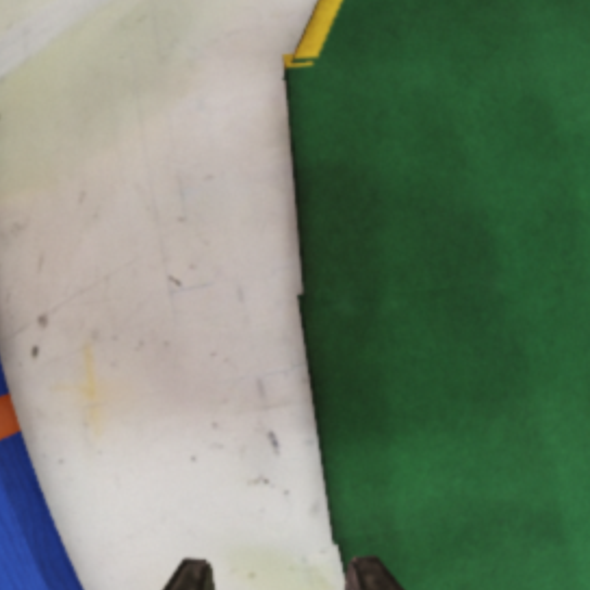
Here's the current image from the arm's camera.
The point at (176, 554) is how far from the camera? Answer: It's 15.6 cm away.
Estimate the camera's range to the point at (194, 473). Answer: The depth is 15.5 cm.
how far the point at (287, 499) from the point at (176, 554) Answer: Somewhere around 4.6 cm.
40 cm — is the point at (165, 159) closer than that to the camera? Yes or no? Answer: yes
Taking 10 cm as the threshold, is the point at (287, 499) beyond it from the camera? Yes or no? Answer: yes
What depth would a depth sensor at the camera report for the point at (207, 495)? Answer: Roughly 15.5 cm.
